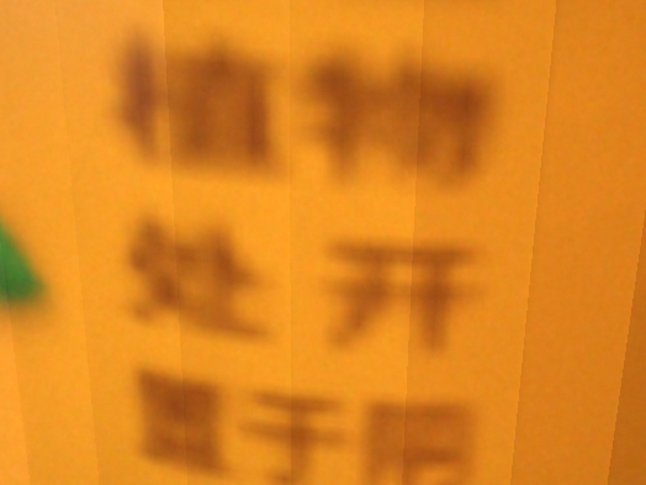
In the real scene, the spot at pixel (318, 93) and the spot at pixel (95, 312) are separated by 0.017 m, point to point.
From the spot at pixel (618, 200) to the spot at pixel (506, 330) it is 0.008 m.
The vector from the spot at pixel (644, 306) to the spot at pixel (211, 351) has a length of 0.021 m.
